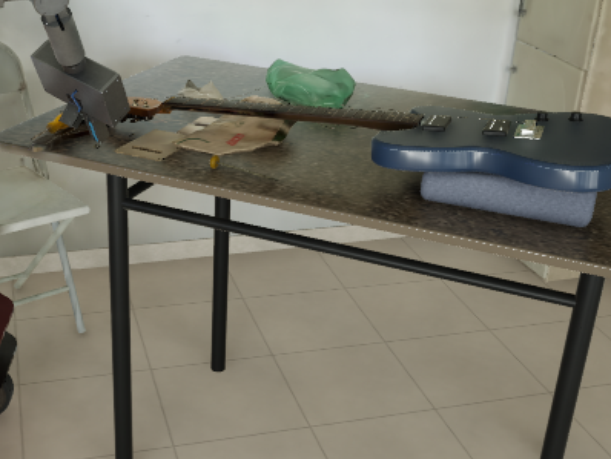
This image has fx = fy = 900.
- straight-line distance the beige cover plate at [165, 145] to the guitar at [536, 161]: 0.63 metres
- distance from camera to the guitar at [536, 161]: 1.29 metres
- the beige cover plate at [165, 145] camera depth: 1.56 metres
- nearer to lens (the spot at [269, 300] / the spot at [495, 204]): the spot at [495, 204]
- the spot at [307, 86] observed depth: 1.84 metres
